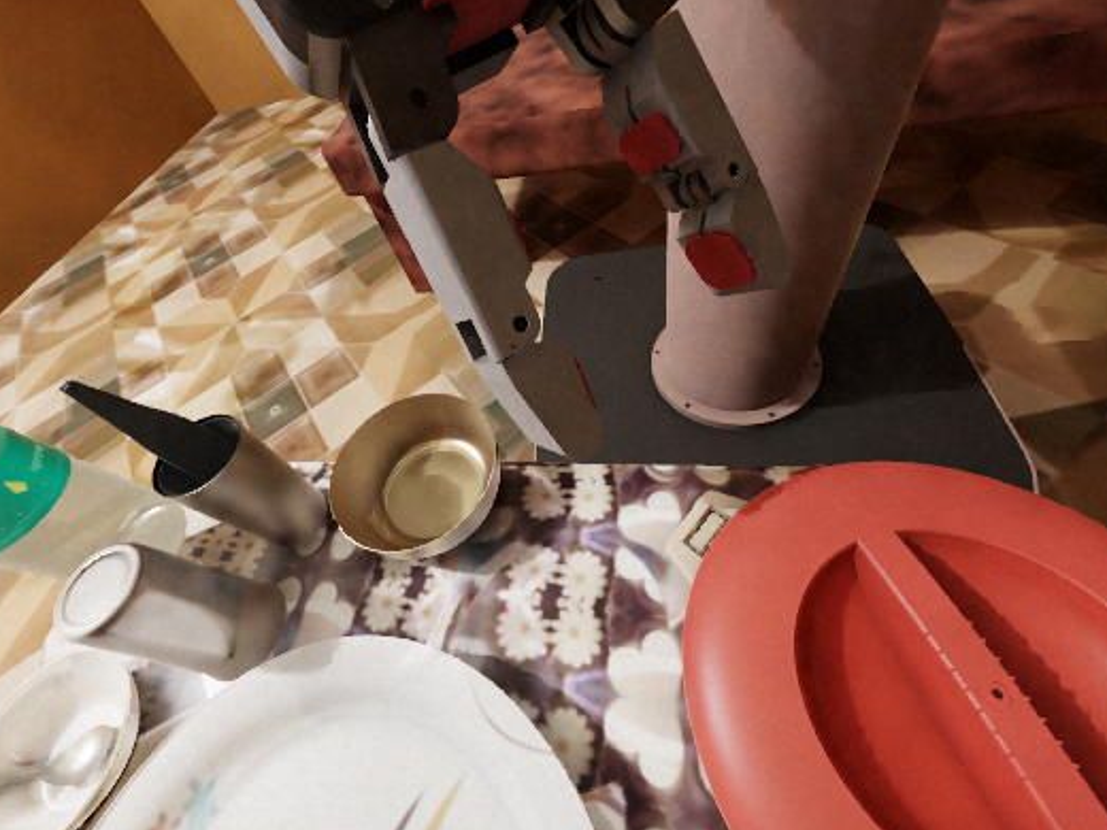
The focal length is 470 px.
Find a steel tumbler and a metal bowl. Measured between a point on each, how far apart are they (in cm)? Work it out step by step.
Steel tumbler: pixel (248, 488), depth: about 30.1 cm
Metal bowl: pixel (384, 488), depth: about 37.7 cm
Gap in the image plane: about 6.6 cm
Depth gap = 37.7 - 30.1 = 7.6 cm
Total distance = sqrt(gap in the image plane^2 + depth gap^2) = sqrt(6.6^2 + 7.6^2) = 10.1 cm
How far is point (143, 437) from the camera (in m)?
0.28
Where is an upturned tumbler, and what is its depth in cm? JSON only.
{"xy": [124, 582], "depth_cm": 24.9}
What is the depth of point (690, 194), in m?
0.22
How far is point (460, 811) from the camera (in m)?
0.25
